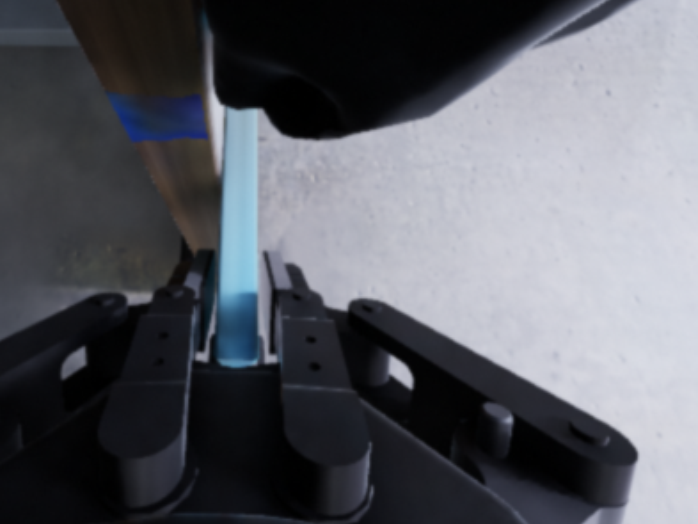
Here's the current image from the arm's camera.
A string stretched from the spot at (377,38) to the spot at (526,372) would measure 630 mm.
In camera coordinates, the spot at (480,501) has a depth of 72 mm.
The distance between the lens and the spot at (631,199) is 718 mm.
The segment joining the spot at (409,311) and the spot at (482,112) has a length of 341 mm.
